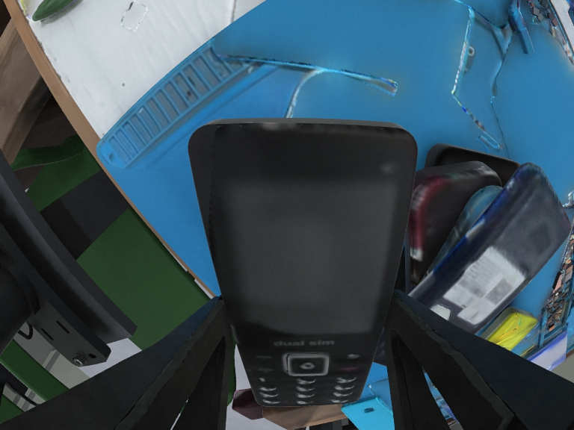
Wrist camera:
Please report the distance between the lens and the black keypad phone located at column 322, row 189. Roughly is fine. approx. 3 inches
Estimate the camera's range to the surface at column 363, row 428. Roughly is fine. approx. 12 inches
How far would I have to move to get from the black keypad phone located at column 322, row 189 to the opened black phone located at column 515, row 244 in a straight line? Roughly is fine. approx. 4 inches
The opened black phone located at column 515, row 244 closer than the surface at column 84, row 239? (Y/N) Y
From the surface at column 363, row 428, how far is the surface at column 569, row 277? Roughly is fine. approx. 12 inches
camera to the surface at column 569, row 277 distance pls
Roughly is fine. approx. 7 inches
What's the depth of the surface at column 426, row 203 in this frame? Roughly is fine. approx. 5 inches
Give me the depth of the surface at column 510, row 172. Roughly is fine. approx. 5 inches
